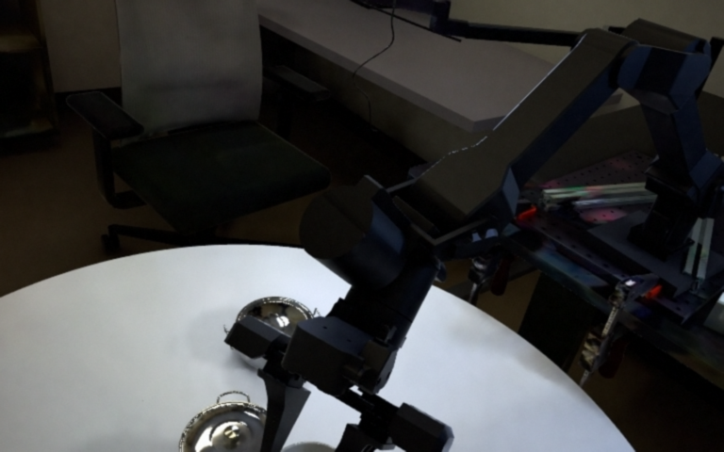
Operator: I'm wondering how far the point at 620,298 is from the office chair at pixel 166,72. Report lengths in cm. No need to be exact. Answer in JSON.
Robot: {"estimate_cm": 130}
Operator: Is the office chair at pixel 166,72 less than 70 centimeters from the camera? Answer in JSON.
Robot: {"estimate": false}
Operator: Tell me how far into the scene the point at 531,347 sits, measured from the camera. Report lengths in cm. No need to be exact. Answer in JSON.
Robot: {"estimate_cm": 81}
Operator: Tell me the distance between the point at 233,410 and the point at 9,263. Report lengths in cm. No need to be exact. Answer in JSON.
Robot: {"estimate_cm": 166}
